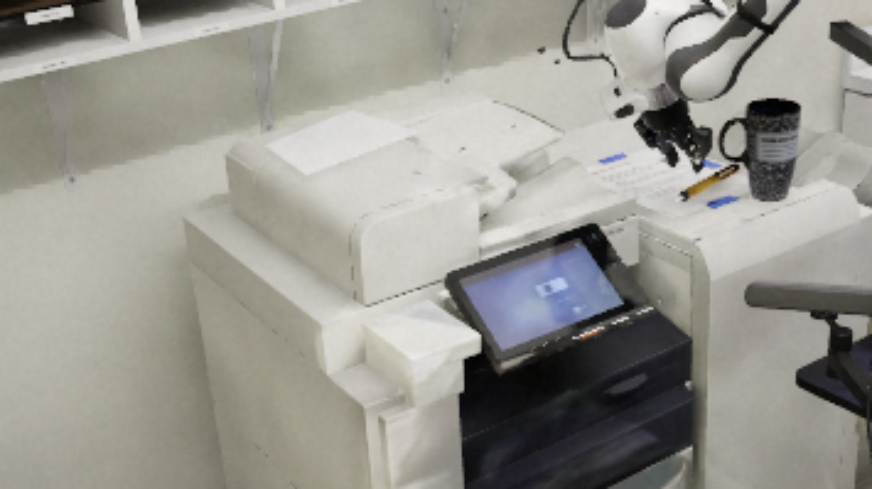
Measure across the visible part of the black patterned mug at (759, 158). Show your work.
Physical size ≈ 17.2 cm
Edges: (759, 98), (759, 201)
Apparent size = 201 - 98 = 103 px
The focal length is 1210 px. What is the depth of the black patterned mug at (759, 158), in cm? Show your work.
Depth = focal length * physical size / apparent size = 1210 * 17.2 / 103 = 202.1 cm
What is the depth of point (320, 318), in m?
1.761
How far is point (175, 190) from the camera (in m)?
2.257
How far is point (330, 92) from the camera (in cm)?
235.3
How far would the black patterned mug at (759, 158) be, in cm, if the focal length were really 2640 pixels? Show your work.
Depth = focal length * physical size / apparent size = 2640 * 17.2 / 103 = 440.9 cm
